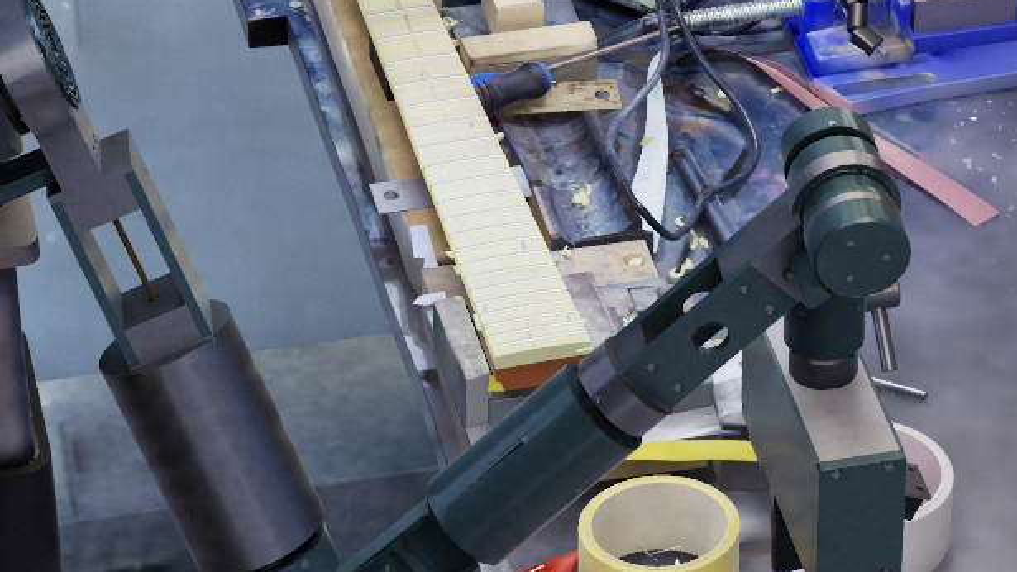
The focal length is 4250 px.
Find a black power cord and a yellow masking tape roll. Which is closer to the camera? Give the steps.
Black power cord: at (663, 35), depth ~ 268.3 cm
Yellow masking tape roll: at (667, 519), depth ~ 240.2 cm
Depths: 240.2 < 268.3
Closer: yellow masking tape roll
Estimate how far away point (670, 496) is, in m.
2.392
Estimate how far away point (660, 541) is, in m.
2.412
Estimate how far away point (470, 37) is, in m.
2.708
